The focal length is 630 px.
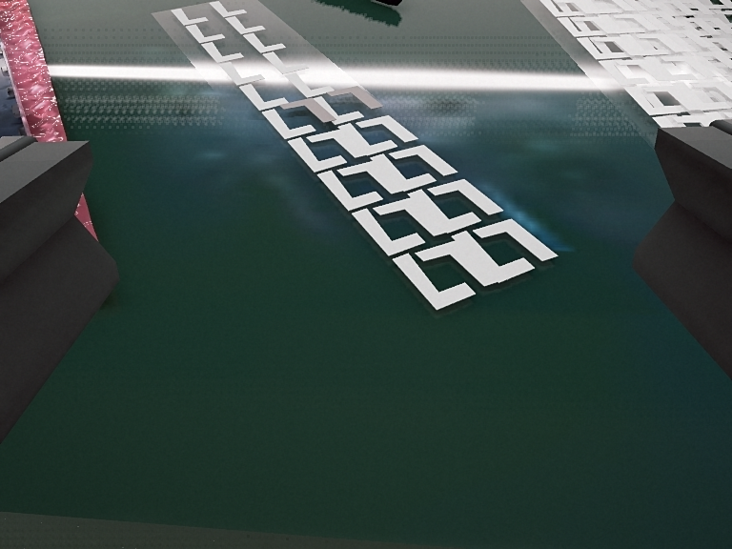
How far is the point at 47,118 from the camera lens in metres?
0.260

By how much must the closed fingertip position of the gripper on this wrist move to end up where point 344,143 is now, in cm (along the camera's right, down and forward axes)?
(-1.0, -3.5, 14.4)

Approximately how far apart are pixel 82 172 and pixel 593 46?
28.7 centimetres

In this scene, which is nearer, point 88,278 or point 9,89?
point 88,278

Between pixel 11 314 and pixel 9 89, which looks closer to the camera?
pixel 11 314

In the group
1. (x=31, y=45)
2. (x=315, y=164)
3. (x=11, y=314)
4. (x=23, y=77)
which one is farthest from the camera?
(x=31, y=45)

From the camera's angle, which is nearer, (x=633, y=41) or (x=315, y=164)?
(x=315, y=164)

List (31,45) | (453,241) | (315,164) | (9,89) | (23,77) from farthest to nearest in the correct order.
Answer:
(31,45)
(23,77)
(9,89)
(315,164)
(453,241)

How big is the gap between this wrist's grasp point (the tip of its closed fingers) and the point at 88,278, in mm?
47

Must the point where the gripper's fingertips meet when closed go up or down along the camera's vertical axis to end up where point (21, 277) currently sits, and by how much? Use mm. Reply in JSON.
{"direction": "down", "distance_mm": 17}

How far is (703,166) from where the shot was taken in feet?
0.248

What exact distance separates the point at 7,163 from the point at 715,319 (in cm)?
8.8

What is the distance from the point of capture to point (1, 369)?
6.7 cm

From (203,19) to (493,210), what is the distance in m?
0.220

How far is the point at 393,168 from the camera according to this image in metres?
0.235

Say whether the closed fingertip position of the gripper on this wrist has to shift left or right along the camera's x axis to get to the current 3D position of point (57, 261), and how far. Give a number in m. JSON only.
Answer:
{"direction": "left", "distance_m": 0.042}

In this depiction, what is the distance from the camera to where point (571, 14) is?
34.0 cm

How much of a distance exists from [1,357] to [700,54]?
33.1 centimetres

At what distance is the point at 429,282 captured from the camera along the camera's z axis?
0.621 feet

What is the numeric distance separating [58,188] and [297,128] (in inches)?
7.35

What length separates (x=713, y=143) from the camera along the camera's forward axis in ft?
0.260

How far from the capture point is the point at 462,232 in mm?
207

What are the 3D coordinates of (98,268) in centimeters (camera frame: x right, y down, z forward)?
(-3.8, -0.1, 9.1)

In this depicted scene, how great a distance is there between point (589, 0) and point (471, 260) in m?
0.237

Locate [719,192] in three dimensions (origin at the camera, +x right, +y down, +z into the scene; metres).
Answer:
(0.041, -0.010, 0.073)

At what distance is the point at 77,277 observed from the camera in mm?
85

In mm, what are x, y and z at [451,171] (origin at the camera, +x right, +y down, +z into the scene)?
(32, -38, 233)
